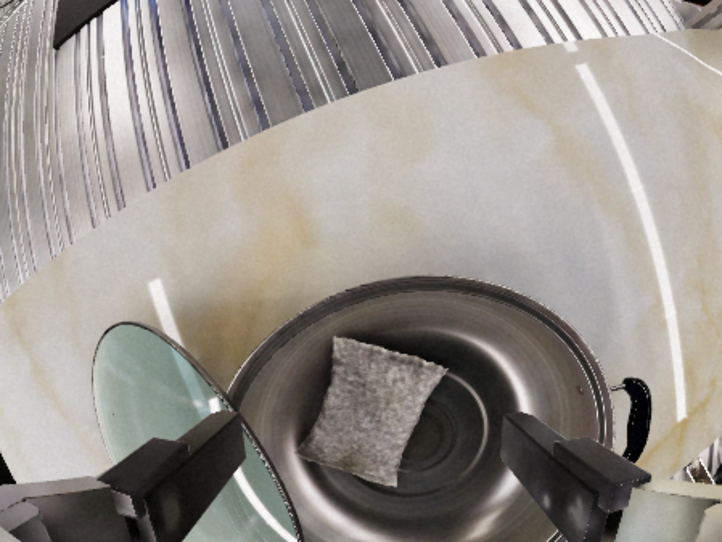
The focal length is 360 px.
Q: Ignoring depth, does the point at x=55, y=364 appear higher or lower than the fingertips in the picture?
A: Higher
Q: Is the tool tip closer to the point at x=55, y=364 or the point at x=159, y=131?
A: The point at x=159, y=131
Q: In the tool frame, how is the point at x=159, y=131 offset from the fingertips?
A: Left: 20.0 centimetres, up: 20.0 centimetres, forward: 15.4 centimetres
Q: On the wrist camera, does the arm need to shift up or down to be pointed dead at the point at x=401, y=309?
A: Up
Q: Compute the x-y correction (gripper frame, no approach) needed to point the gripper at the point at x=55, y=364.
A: Left: 36.1 centimetres, down: 3.3 centimetres
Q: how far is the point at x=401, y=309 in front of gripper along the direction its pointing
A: Roughly 14.8 centimetres
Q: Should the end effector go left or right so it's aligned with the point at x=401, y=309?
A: Right
